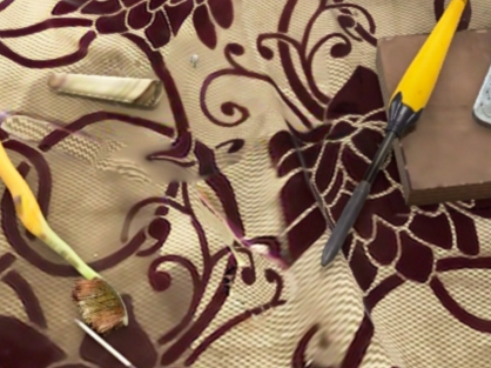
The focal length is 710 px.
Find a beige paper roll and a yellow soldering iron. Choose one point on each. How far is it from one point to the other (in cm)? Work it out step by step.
Beige paper roll: at (145, 95), depth ~ 44.5 cm
Yellow soldering iron: at (426, 72), depth ~ 42.7 cm
Difference across the image ~ 17.4 cm
Depth difference = 44.5 - 42.7 = 1.8 cm
Straight-line distance = sqrt(difference across the image**2 + depth difference**2) = sqrt(17.4**2 + 1.8**2) = 17.5 cm
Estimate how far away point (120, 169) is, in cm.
42.7
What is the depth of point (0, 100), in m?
0.452
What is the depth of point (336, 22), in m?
0.493
